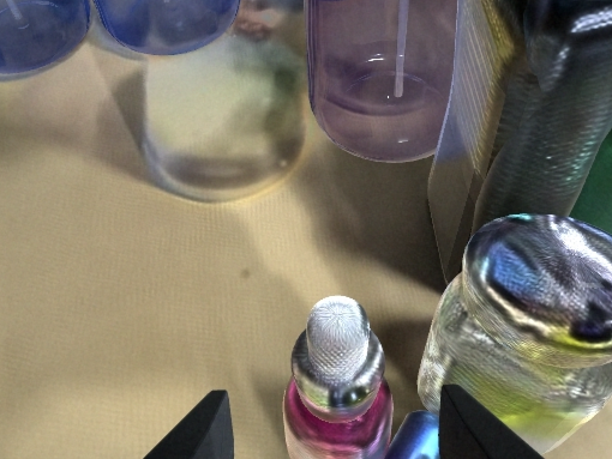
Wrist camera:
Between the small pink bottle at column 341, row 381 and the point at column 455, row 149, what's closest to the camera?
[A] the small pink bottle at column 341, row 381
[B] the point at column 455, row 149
A

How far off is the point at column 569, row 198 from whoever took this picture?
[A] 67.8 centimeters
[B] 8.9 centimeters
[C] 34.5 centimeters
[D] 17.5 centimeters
D

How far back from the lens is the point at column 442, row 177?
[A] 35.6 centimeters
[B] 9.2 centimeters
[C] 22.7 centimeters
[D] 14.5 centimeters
C

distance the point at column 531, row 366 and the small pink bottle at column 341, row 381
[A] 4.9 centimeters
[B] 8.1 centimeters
A

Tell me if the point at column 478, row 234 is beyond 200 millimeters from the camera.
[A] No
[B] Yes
A

